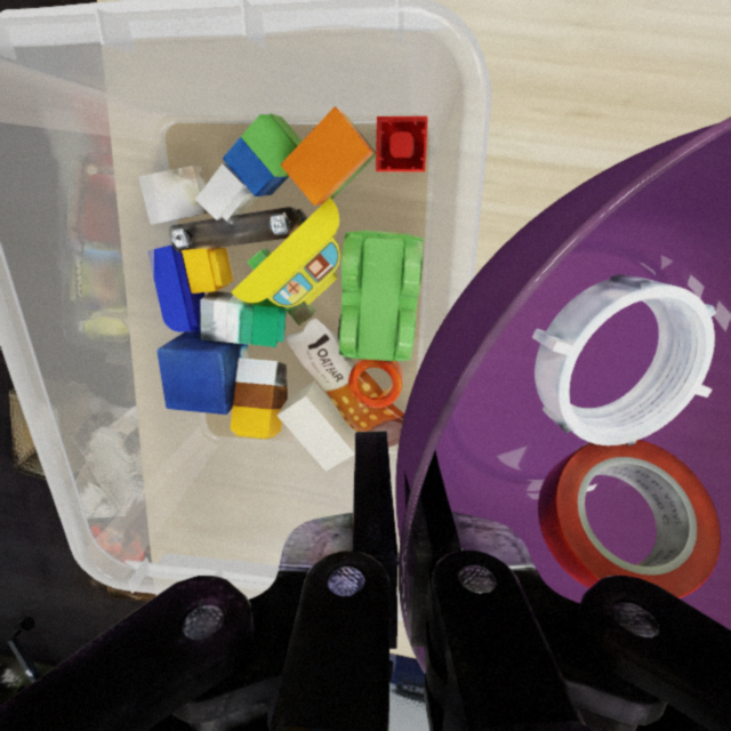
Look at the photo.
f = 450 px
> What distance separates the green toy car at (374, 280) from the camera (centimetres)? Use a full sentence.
From where the picture was taken, the green toy car at (374, 280) is about 32.1 centimetres away.
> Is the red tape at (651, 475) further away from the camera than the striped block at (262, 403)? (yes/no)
No.
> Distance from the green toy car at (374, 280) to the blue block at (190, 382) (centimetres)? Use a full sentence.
The 3D distance between the blue block at (190, 382) and the green toy car at (374, 280) comes to 15.9 centimetres.
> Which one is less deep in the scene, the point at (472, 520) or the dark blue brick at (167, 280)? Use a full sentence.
Measured from the camera, the closer of the point at (472, 520) and the dark blue brick at (167, 280) is the point at (472, 520).
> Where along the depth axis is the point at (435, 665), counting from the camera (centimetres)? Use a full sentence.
Measured from the camera, the point at (435, 665) is 6.6 centimetres away.
